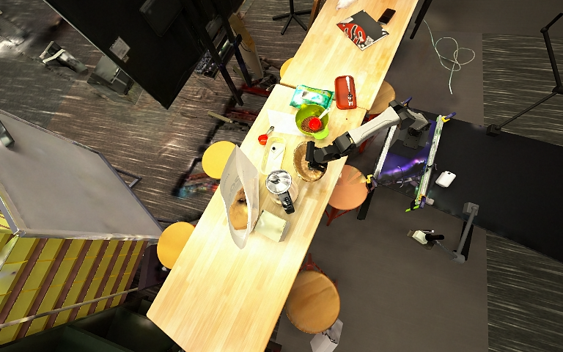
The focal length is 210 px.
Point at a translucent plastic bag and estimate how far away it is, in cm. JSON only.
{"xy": [238, 210], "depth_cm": 103.1}
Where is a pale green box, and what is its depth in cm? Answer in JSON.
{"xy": [268, 227], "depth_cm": 92.3}
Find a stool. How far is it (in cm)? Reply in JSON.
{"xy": [316, 312], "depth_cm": 118.6}
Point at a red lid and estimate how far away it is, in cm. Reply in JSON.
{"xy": [343, 89], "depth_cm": 126.1}
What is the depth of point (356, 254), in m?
1.84
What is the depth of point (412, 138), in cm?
110.6
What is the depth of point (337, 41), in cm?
138.4
